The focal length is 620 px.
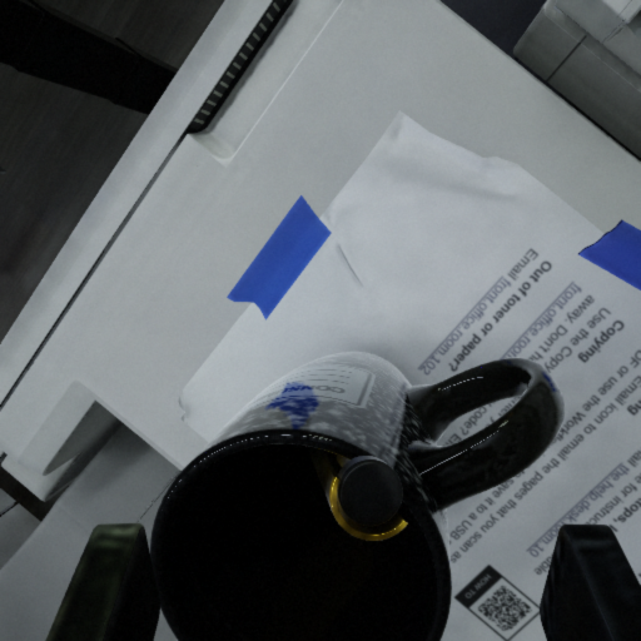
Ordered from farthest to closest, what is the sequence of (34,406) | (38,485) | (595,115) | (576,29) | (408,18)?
1. (38,485)
2. (34,406)
3. (595,115)
4. (408,18)
5. (576,29)

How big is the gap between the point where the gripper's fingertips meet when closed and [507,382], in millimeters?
140

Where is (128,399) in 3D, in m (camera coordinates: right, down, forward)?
(-0.109, 0.045, 0.352)

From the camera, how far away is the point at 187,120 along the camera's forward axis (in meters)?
0.32

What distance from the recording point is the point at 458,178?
0.976 feet

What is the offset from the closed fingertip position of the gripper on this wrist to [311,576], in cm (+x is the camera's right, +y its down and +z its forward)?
(-0.8, 6.4, 13.8)

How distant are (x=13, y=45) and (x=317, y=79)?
1.782 feet

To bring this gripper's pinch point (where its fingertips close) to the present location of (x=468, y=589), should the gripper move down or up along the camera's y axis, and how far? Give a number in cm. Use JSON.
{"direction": "down", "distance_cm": 10.9}

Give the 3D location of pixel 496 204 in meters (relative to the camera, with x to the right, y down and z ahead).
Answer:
(0.084, -0.056, 0.297)

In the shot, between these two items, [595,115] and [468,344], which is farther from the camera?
[595,115]

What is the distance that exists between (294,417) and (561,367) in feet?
0.59

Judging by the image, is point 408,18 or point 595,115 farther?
point 595,115

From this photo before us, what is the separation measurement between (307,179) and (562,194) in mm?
123

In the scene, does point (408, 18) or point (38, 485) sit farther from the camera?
point (38, 485)

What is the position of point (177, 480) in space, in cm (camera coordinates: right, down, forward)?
(-4.1, 4.5, 17.5)

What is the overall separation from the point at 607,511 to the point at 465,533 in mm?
72

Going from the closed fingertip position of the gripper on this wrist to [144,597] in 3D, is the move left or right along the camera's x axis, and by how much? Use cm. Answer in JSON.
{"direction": "left", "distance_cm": 3.1}

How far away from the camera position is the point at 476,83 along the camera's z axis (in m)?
0.29

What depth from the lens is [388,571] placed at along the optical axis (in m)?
0.23

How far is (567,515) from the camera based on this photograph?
1.045ft

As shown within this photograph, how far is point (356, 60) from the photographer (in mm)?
298

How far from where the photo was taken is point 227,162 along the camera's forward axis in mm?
318

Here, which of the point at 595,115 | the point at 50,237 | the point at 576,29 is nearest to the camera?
the point at 576,29

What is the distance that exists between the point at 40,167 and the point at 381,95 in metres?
1.30

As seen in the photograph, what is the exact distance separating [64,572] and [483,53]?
1.394 ft

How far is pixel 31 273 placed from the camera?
1.44 m

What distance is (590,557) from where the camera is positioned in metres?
0.09
